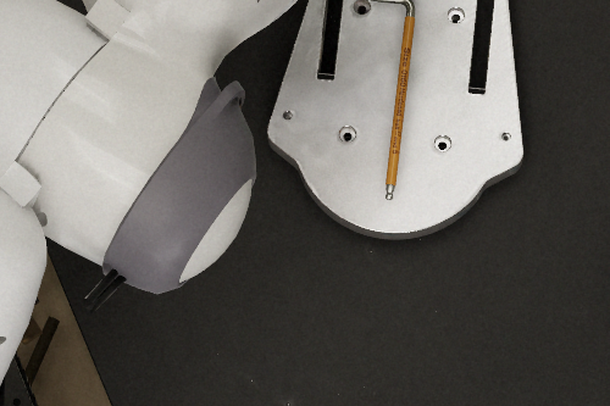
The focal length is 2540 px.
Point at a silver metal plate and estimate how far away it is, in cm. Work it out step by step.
Position in the image: (494, 149)
Edge pixels: (269, 120), (520, 120)
Span in the image = 520 - 269 = 251 px
Actual span ~ 18.4 cm
Distance = focal length * actual span / span in the image = 2540 * 18.4 / 251 = 186.2 cm
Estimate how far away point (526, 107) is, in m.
1.890
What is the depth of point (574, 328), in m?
1.847
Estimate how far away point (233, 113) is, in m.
1.336
